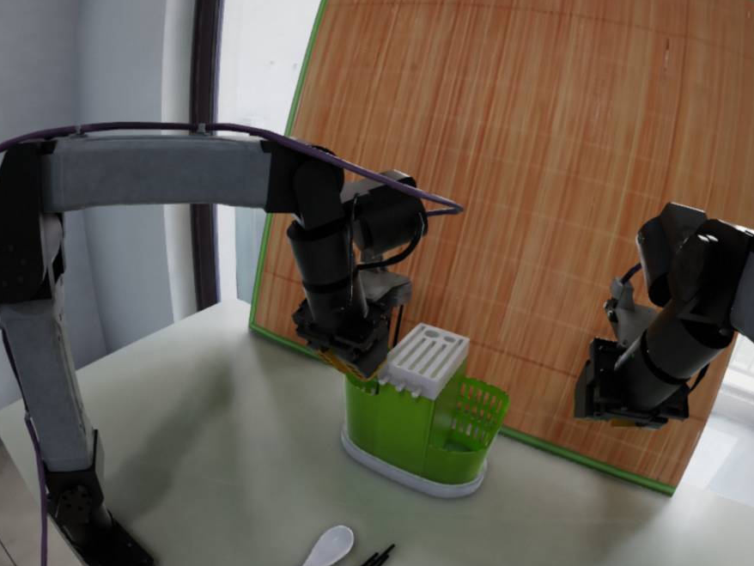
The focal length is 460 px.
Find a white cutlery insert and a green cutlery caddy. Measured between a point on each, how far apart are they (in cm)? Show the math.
White cutlery insert: pixel (415, 363), depth ≈ 55.0 cm
Green cutlery caddy: pixel (389, 438), depth ≈ 59.3 cm
Offset in the image plane ≈ 11.0 cm
Depth offset = 59.3 − 55.0 = 4.3 cm
Distance = √(offset in the image plane² + depth offset²) = √(11.0² + 4.3²) = 11.8 cm
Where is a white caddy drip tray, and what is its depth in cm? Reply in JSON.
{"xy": [413, 482], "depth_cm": 59.7}
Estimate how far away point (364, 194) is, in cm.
38.8
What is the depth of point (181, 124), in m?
0.313
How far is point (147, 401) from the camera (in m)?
0.708
